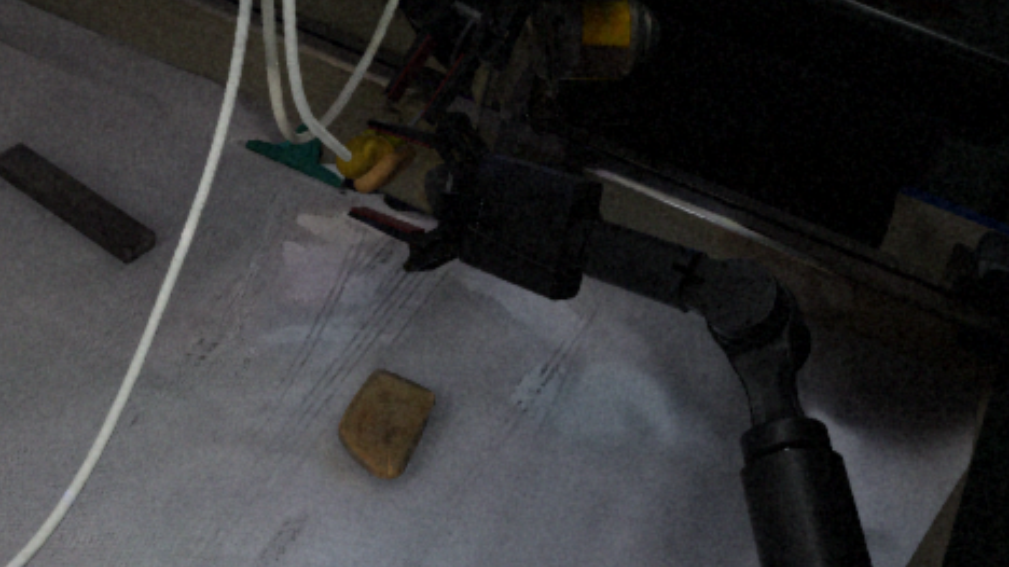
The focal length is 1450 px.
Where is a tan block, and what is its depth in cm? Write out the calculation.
Position in the image: (376, 445)
Edges: (347, 405), (420, 441)
Size in the image = √((420 - 347)² + (441 - 405)²) = 81 px
Actual size ≈ 8.5 cm
Distance from the camera = focal length · actual size / size in the image = 1450 · 8.5 / 81 = 152.2 cm
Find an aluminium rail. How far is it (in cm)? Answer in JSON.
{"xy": [885, 274], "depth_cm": 179.7}
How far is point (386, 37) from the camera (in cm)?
211.3
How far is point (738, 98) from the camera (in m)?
2.04
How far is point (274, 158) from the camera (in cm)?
184.1
